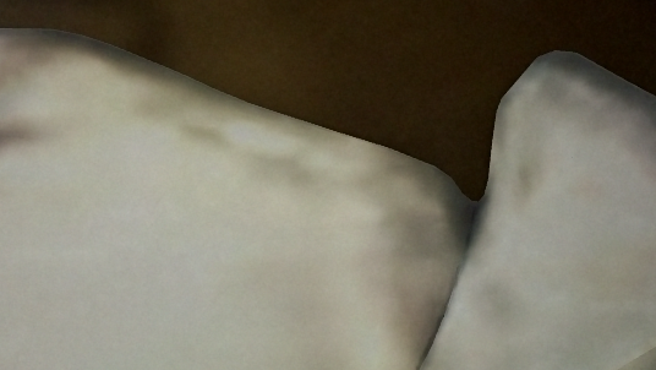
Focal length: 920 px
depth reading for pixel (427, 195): 6 inches
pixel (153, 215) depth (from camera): 6 inches
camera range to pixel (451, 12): 8 inches
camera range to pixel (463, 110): 7 inches
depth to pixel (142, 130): 6 inches
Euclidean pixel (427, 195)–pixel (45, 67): 3 inches
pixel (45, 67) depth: 6 inches
